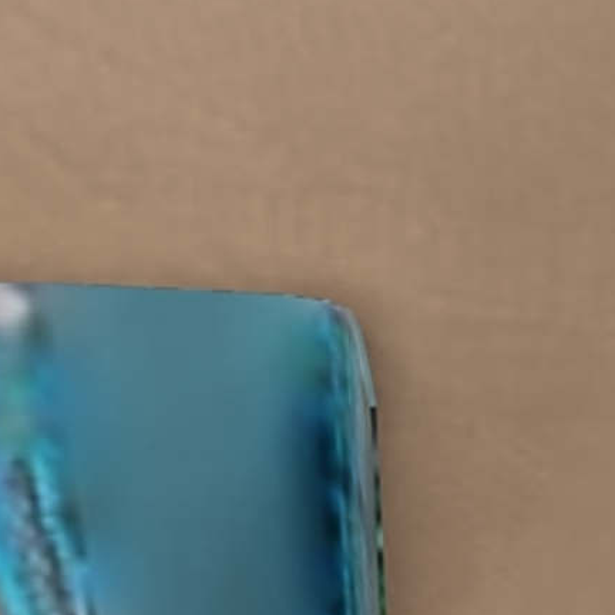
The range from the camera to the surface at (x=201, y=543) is 18.2cm.
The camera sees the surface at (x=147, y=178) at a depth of 16.8cm.
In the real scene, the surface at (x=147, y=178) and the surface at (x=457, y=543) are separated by 7.8cm, point to point.
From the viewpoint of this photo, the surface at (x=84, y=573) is 18.3cm away.
